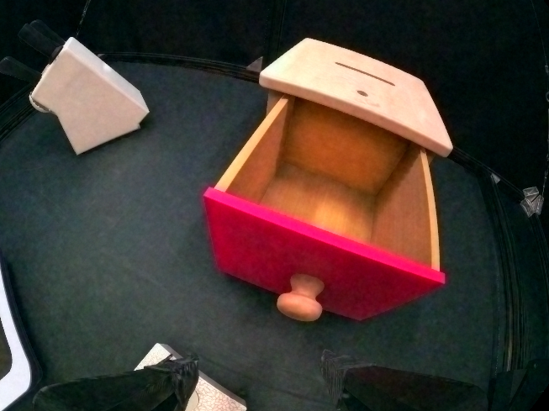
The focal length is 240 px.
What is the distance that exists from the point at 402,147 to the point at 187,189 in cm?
19.7

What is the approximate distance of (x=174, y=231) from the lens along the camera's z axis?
0.189 meters

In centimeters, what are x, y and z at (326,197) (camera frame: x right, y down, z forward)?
(4.8, -0.7, 21.3)

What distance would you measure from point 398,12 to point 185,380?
0.415 m

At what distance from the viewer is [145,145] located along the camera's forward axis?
0.243m

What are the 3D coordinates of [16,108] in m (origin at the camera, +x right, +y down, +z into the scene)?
(-0.598, -0.219, 0.274)

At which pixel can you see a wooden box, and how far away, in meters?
(311, 165), 0.224 meters

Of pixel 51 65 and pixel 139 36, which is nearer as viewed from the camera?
pixel 51 65

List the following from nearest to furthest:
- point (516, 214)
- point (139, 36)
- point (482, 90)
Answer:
1. point (482, 90)
2. point (516, 214)
3. point (139, 36)

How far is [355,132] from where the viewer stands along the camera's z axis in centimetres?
17.9

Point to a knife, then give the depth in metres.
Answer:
[27, 71], 0.109 metres

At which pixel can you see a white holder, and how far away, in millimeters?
(75, 97), 167 millimeters

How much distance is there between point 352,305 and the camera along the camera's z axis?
13.4cm

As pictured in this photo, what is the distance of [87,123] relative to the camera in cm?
19.8

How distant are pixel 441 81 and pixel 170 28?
48.7 centimetres

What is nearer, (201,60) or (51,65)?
(51,65)

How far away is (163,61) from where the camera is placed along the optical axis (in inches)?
15.00

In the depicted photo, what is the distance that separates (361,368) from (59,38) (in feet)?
1.230

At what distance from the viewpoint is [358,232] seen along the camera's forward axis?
7.72 inches

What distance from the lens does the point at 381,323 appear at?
165mm
